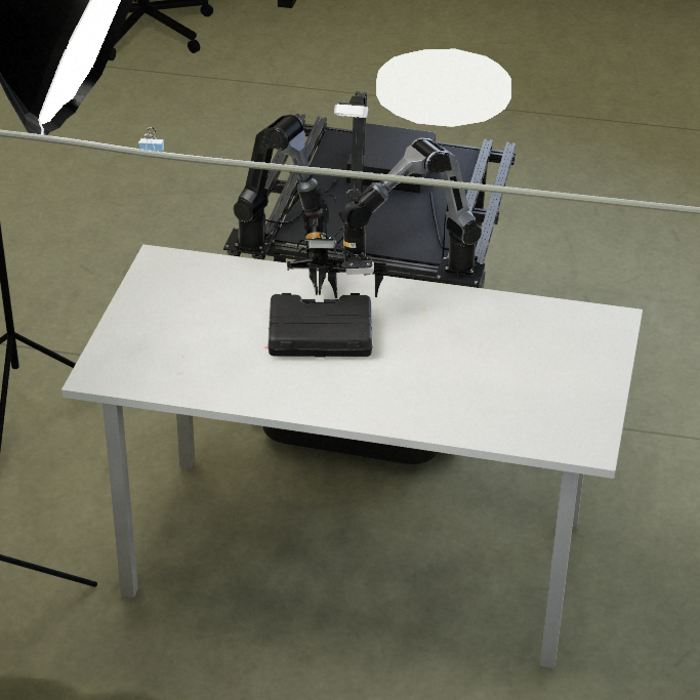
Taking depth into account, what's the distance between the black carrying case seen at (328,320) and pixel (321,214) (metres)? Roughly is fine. Roughly 0.3m.
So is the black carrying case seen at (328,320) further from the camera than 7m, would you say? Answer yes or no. No.
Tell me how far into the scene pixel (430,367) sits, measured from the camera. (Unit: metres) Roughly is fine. Roughly 4.4m.
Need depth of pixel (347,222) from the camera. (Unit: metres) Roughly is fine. Roughly 4.4m.
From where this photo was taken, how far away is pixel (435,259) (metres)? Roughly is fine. Roughly 4.8m.
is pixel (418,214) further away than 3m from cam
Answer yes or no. Yes.
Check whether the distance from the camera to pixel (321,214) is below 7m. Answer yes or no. Yes.
